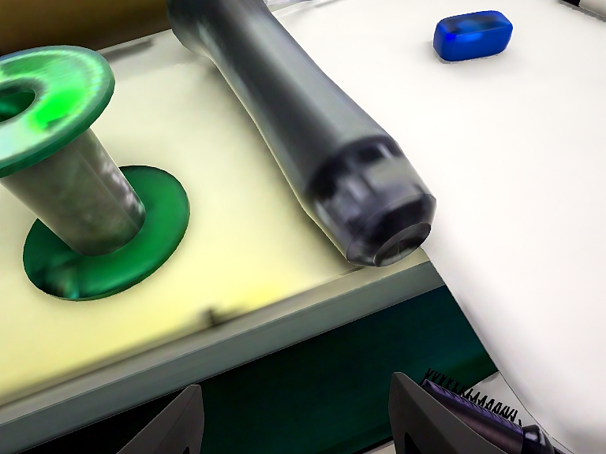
Considering the dark grey cylinder at pixel (x=323, y=167) and pixel (x=391, y=117), the one nearest the gripper tips turns out to be the dark grey cylinder at pixel (x=323, y=167).
From the lens, pixel (x=528, y=48) is about 23.7 centimeters away.
Aiming the tool tip at pixel (x=528, y=48) without moving forward requires 14.9 centimeters to the right and 10.3 centimeters up.
The lateral shift required before the jaws line up with pixel (x=437, y=109) is 8.1 centimeters to the right.
Along the tool axis, pixel (x=437, y=109) sits beyond the tool tip by 13.7 centimeters.
